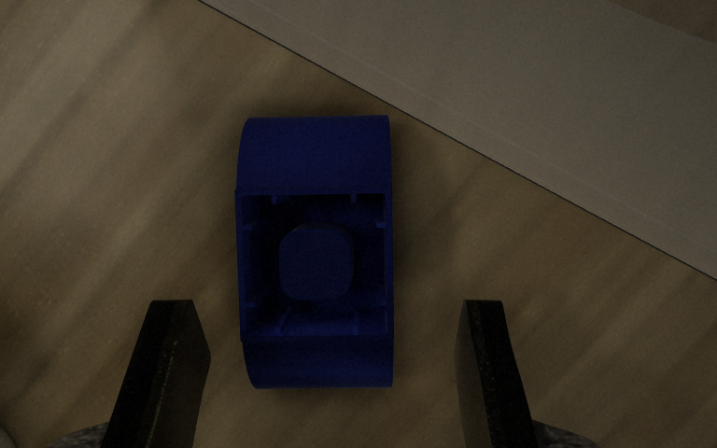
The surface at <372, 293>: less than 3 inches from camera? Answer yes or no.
No.
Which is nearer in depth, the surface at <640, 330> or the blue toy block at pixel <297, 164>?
The blue toy block at pixel <297, 164>.
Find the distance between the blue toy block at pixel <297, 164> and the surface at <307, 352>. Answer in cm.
~3.9 centimetres.
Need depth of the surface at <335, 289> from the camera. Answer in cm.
~10.5 centimetres.
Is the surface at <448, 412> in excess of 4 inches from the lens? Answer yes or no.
Yes.
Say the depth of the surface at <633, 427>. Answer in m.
~0.132 metres.
